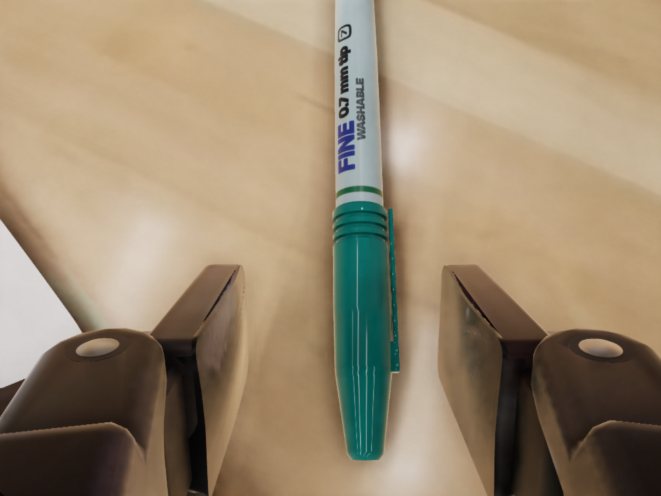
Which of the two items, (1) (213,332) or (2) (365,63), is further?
(2) (365,63)

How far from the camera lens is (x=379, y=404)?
106 mm

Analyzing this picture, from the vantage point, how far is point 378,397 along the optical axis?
10.6 cm

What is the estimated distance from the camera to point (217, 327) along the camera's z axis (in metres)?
0.07

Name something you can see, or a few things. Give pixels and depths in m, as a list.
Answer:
- marker [354,64]: 0.128 m

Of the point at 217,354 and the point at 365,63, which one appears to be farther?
the point at 365,63

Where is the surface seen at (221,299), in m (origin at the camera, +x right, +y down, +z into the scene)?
(-0.016, 0.007, 0.079)

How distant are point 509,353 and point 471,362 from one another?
0.01 meters

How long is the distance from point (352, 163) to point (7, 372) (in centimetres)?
8.3

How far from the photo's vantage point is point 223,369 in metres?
0.07

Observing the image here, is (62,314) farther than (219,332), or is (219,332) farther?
(62,314)

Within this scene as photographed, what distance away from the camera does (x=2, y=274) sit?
11.5 cm

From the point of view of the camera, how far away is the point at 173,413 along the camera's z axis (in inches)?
2.41

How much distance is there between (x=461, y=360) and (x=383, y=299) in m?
0.03

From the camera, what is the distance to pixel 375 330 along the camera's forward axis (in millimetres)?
109

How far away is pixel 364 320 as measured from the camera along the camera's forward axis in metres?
0.11

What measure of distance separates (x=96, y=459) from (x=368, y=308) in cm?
8.2

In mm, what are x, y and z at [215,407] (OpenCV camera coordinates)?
(-15, 21, 71)
